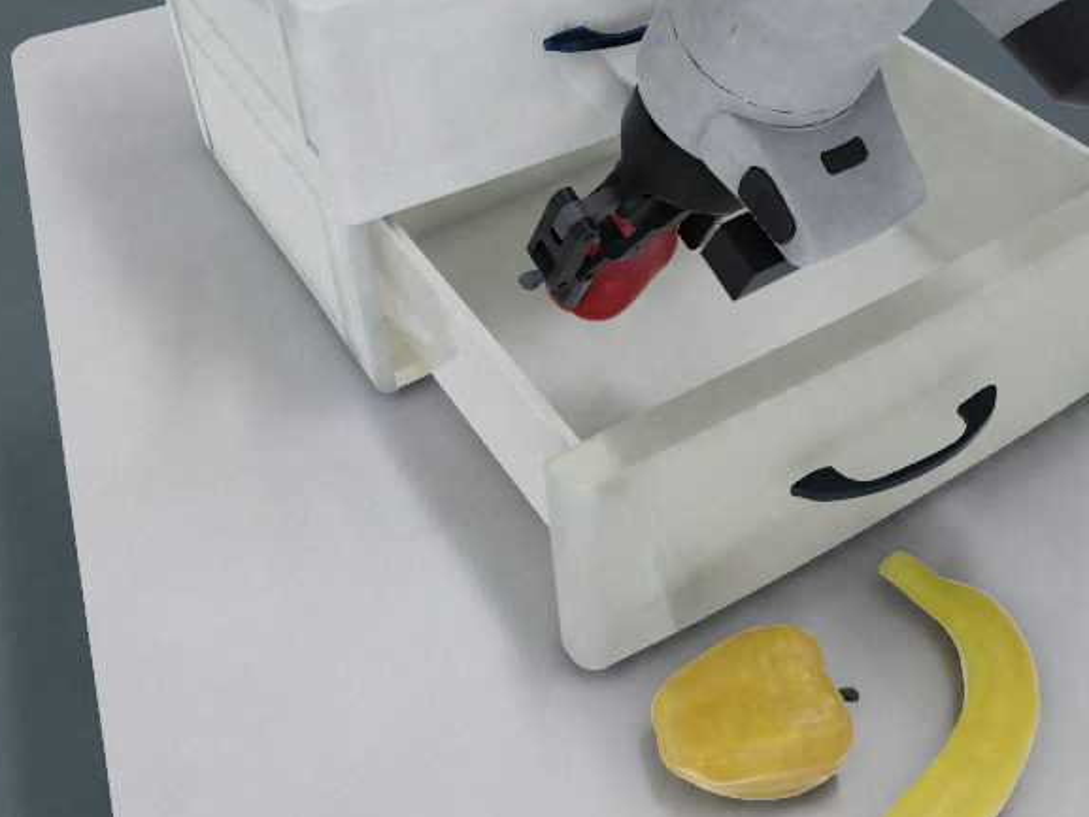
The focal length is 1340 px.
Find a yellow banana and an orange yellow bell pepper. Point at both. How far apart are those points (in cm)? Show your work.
Yellow banana: pixel (963, 799), depth ≈ 60.5 cm
Orange yellow bell pepper: pixel (782, 699), depth ≈ 62.4 cm
Difference in the image plane ≈ 8.6 cm
Depth difference = 62.4 - 60.5 = 1.9 cm
Total distance = √(difference in the image plane² + depth difference²) = √(8.6² + 1.9²) = 8.8 cm
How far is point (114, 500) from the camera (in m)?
0.826
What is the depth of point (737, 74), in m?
0.501
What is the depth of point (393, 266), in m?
0.814
